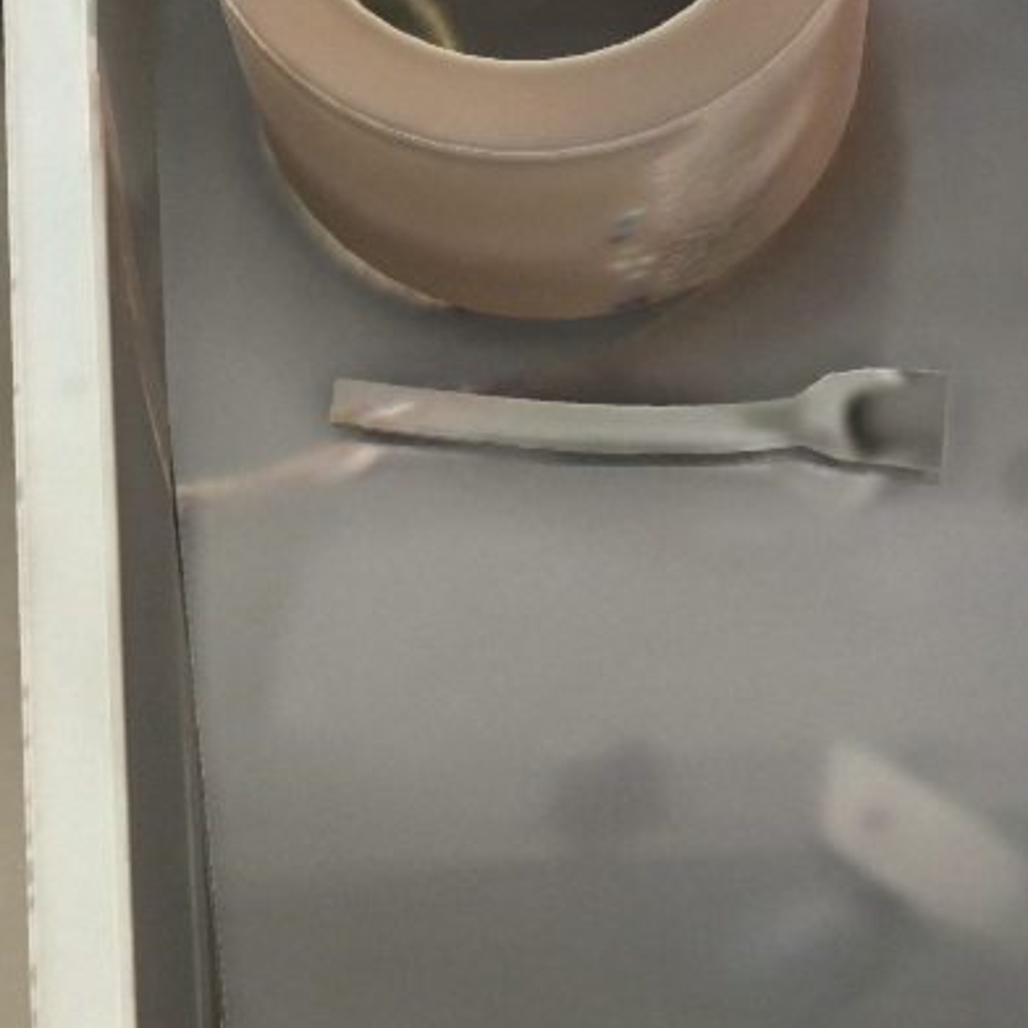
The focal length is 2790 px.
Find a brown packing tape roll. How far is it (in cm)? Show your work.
Position in the image: (628, 205)
Opposite edges: (257, 110), (849, 110)
Apparent size = 849 - 257 = 592 px
Real size ≈ 10.5 cm
Distance from the camera = focal length * real size / apparent size = 2790 * 10.5 / 592 = 49.5 cm
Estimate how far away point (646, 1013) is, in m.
0.49
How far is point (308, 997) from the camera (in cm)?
50.0
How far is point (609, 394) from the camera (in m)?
0.52
